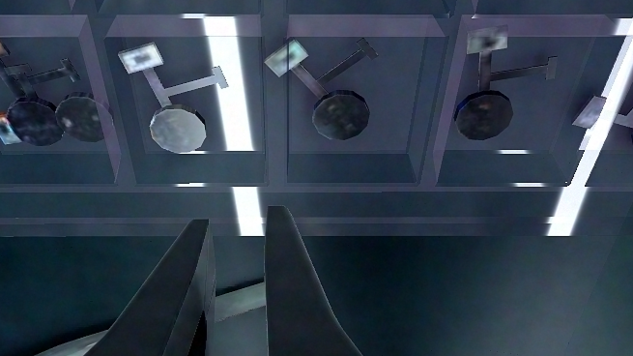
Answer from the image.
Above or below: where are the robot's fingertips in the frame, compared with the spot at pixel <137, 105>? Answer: below
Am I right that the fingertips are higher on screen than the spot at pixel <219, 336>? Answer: yes
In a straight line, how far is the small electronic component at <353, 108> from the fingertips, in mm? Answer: 47 mm
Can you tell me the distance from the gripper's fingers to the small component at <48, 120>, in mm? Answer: 61 mm
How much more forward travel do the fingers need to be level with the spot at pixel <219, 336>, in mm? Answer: 46 mm
